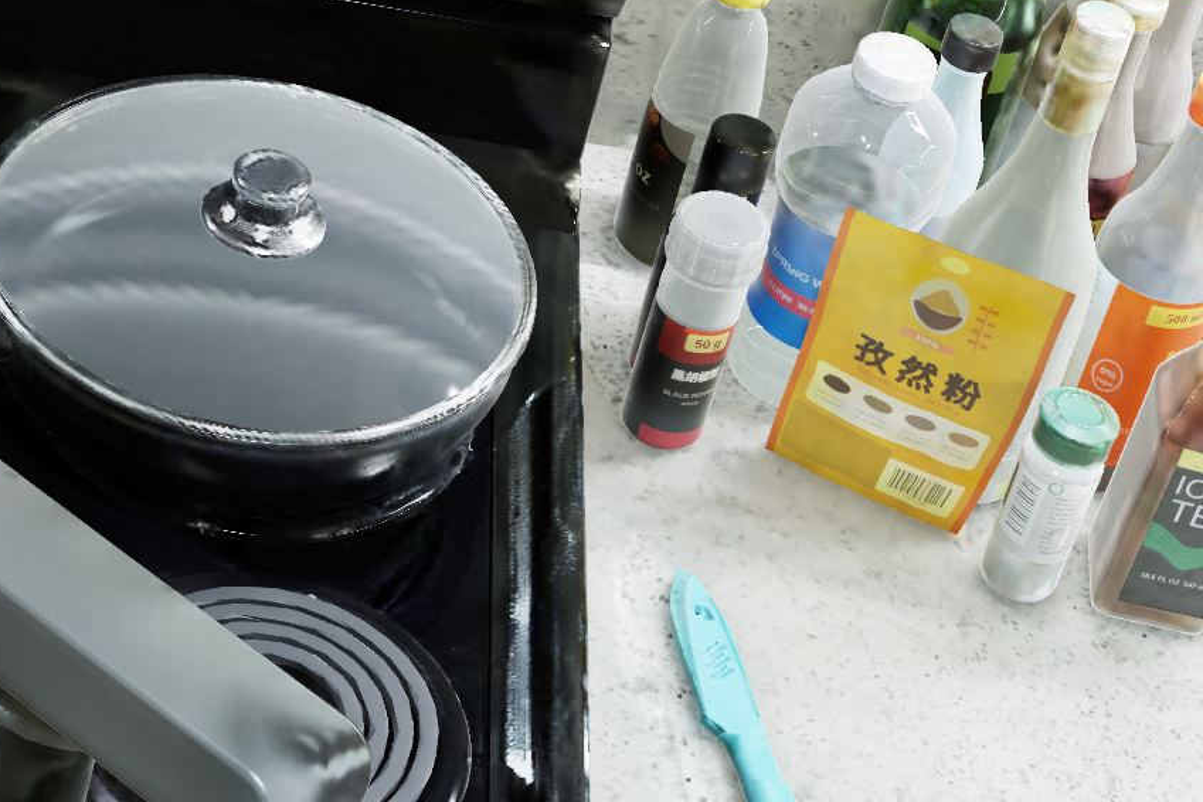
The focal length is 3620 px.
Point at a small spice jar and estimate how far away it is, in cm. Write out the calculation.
Pixel: (1020, 566)
Edge pixels: (999, 506), (1075, 538)
Apparent size = √((1075 - 999)² + (538 - 506)²) = 82 px
Physical size ≈ 4.0 cm
Depth = focal length × physical size / apparent size = 3620 × 4.0 / 82 = 176.6 cm
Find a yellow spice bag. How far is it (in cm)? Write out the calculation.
Pixel: (945, 405)
Edge pixels: (806, 330), (1024, 417)
Apparent size = √((1024 - 806)² + (417 - 330)²) = 235 px
Physical size ≈ 11.6 cm
Depth = focal length × physical size / apparent size = 3620 × 11.6 / 235 = 178.7 cm
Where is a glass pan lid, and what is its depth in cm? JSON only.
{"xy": [233, 220], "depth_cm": 169.0}
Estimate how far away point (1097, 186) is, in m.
1.87
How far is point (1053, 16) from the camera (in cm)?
198.4
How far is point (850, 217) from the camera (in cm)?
176.8
